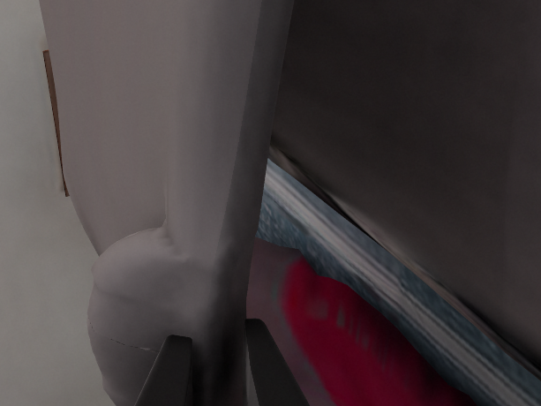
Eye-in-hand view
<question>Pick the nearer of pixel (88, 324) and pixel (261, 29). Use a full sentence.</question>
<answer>Between pixel (88, 324) and pixel (261, 29), the lens is nearest to pixel (261, 29).</answer>
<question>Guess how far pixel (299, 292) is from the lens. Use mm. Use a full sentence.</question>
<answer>Seen from the camera, pixel (299, 292) lies at a depth of 449 mm.</answer>
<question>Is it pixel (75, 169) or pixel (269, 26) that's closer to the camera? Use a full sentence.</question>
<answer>Between pixel (75, 169) and pixel (269, 26), the lens is nearest to pixel (269, 26).</answer>
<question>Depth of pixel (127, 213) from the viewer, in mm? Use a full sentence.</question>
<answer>The camera sees pixel (127, 213) at a depth of 142 mm.</answer>
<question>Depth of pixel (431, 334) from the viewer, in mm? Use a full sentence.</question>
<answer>In this image, the depth of pixel (431, 334) is roughly 408 mm.</answer>
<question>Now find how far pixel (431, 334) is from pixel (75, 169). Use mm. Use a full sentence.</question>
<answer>The distance of pixel (75, 169) from pixel (431, 334) is about 250 mm.</answer>
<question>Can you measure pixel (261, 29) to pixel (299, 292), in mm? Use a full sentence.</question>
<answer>Pixel (261, 29) and pixel (299, 292) are 361 mm apart.</answer>
